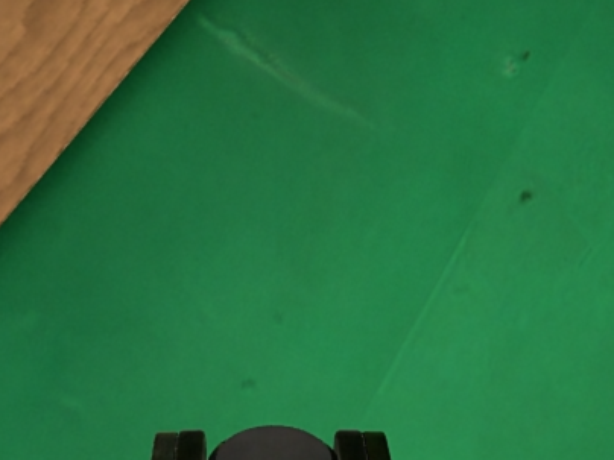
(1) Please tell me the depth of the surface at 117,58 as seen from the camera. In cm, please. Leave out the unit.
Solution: 28.5
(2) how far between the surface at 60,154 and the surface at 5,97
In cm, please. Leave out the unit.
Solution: 1.8
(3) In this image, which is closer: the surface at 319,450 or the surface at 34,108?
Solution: surface at 319,450
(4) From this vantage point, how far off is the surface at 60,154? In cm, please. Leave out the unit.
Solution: 27.9
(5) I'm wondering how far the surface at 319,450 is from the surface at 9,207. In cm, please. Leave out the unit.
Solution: 16.9
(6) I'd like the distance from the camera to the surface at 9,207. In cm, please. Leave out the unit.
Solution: 27.3
